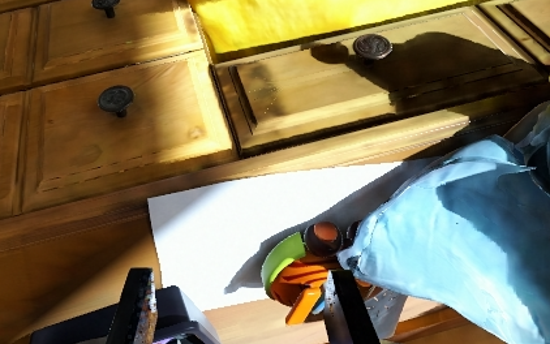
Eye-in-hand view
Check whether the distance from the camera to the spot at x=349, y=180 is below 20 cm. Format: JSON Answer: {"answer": false}
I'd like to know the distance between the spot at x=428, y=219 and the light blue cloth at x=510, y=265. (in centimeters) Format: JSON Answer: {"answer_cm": 6.2}
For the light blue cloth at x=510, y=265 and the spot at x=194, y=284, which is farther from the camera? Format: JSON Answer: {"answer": "spot at x=194, y=284"}
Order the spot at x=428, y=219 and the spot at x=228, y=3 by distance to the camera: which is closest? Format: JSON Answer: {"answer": "spot at x=428, y=219"}
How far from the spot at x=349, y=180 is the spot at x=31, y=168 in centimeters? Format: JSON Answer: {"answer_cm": 25.9}
